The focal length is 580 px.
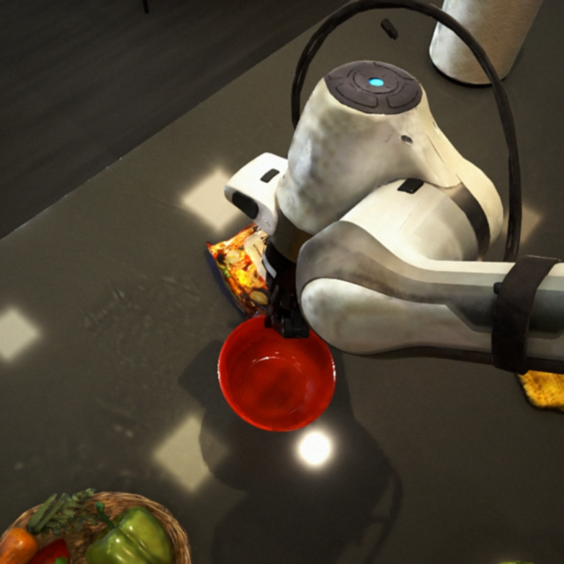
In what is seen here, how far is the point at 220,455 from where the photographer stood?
29.58 inches

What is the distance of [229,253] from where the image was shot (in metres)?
0.871

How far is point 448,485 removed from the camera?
0.745 metres

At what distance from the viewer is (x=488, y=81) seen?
1096 mm

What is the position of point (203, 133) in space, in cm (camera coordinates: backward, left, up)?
(-102.8, 13.9, 26.1)

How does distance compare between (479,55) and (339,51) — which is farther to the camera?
(339,51)

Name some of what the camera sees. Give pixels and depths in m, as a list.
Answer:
- orange carrot (16,551): 0.611 m

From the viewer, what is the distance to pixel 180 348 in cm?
82.3

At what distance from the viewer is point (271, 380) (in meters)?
0.707

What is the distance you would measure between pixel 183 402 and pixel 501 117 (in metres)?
0.543

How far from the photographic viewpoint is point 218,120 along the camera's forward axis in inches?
41.14

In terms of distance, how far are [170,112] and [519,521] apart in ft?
6.510

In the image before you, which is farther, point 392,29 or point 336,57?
point 336,57

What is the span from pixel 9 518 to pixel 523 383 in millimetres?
685

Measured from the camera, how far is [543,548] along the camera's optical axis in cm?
71.2

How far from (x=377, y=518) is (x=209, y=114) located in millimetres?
723

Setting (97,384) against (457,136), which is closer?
(97,384)

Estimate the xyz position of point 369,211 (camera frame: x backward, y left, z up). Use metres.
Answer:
(-0.398, -0.059, 0.048)
